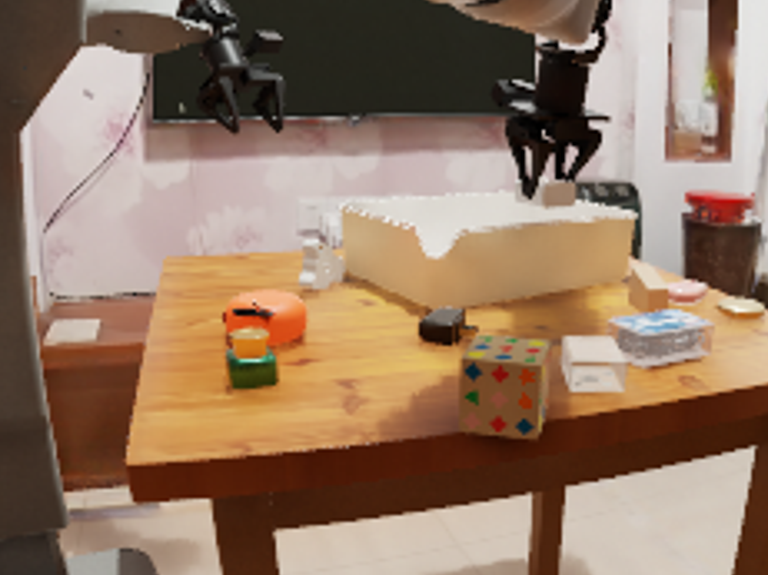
Input: In the real world, how wide is the patterned cube @ (503, 377)?
Output: 60 millimetres.
Input: Nearer to camera: the patterned cube @ (503, 377), or the blue dental floss box @ (649, 327)?
Output: The patterned cube.
Input: Estimate how far from the lens the white storage tray @ (500, 247) is.
Output: 835 millimetres.
